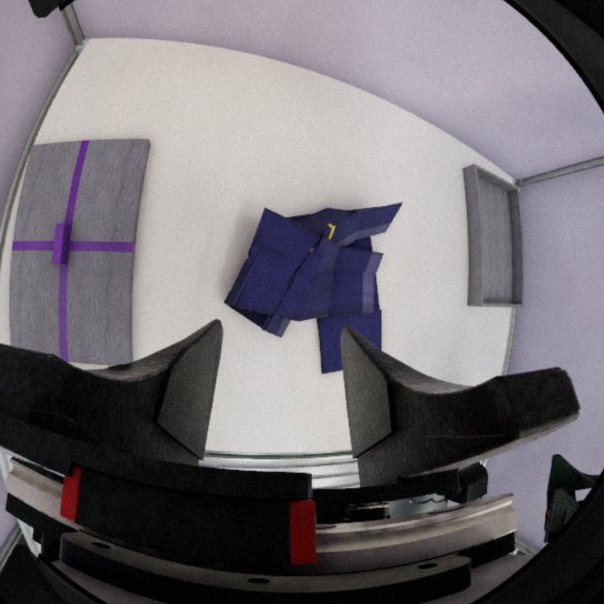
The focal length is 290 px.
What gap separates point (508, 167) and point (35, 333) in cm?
112.4

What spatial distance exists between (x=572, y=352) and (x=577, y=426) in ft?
0.615

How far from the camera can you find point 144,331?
380mm

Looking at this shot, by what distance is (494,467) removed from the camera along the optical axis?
653 millimetres

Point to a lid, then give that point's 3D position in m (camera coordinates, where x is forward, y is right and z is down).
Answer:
(71, 217), at (0.316, -0.330, -0.118)

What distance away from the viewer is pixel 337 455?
49.5 centimetres

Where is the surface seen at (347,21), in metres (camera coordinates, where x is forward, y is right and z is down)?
(0.317, 0.077, -0.457)

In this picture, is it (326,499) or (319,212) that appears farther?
(319,212)

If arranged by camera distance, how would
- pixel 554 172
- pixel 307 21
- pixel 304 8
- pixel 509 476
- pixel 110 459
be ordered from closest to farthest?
pixel 110 459 → pixel 304 8 → pixel 307 21 → pixel 554 172 → pixel 509 476

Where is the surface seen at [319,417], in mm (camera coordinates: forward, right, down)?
(474, 30, 198)

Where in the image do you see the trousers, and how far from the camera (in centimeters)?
[282,286], 36.4 centimeters

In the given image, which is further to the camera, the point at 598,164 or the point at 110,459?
the point at 598,164

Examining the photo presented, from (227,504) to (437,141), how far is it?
0.716 meters

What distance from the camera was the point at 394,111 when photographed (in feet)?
1.653

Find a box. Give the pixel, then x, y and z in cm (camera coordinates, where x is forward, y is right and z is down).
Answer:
[502,280], at (62.0, 50.8, -5.0)

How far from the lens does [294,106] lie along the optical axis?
0.436 m

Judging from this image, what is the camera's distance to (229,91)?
1.305ft

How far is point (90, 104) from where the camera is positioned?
0.320m

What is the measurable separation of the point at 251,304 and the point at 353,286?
0.628 feet

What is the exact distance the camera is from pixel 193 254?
39.9 cm
